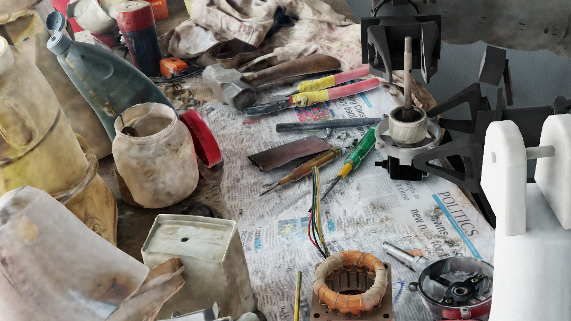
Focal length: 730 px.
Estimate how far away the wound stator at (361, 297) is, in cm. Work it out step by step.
Real size ~ 7.4 cm
Edges: (311, 297), (391, 297)
Size in the image = 391 - 311 = 80 px
Depth = focal length * real size / size in the image = 730 * 7.4 / 80 = 67.5 cm
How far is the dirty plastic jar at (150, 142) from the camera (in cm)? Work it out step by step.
Real size ~ 12.8 cm
Edges: (142, 103), (164, 207)
Size in the image = sqrt((164 - 142)**2 + (207 - 103)**2) = 106 px
Depth = focal length * real size / size in the image = 730 * 12.8 / 106 = 88.2 cm
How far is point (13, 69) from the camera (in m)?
0.710
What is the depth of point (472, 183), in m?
0.803
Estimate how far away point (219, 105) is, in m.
1.071
